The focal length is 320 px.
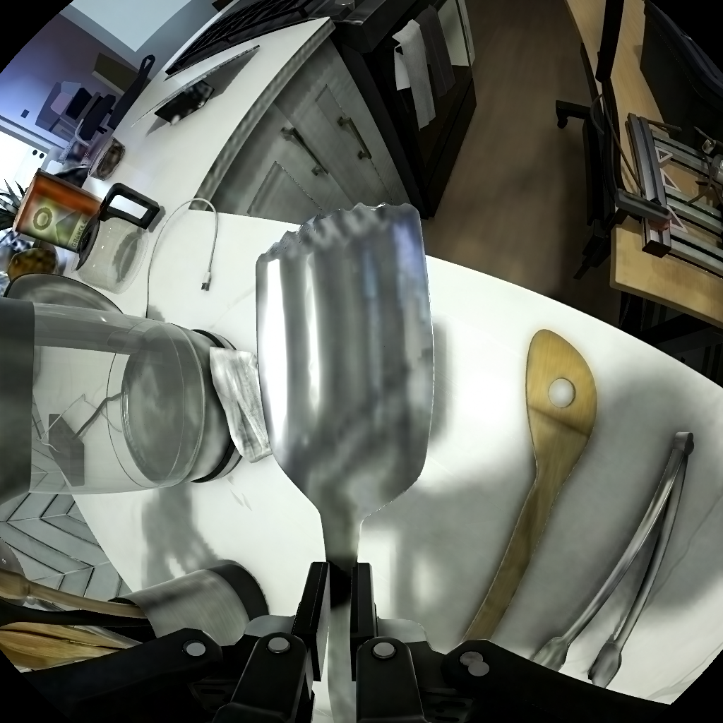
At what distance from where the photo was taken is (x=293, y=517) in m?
0.257

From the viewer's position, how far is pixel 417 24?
17.00 inches

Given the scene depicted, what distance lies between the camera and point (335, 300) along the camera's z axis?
10.2 cm

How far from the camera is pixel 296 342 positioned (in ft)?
0.356

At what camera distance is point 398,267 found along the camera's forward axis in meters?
0.087

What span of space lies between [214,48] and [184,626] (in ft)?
3.977

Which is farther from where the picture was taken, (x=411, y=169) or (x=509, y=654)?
(x=411, y=169)

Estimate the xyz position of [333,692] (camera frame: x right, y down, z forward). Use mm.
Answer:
(-12, 143, 83)

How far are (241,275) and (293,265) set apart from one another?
0.236 meters

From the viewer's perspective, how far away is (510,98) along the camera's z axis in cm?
111.9

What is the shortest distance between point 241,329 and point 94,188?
0.926 meters

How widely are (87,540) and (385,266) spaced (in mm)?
726

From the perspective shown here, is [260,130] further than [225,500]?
Yes

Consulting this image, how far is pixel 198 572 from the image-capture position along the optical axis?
0.233 m

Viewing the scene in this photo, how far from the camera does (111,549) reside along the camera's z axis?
38.0 centimetres

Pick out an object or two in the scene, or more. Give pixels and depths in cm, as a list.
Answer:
- black stove grates [226,39]: 47.2 cm
- metal kitchen utensil [322,435]: 10.3 cm
- white charging cable [205,280]: 32.2 cm
- glass container [111,248]: 33.4 cm

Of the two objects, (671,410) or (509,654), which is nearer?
(509,654)

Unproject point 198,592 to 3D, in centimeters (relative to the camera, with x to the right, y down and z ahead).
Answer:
(-14.0, 19.8, 19.8)
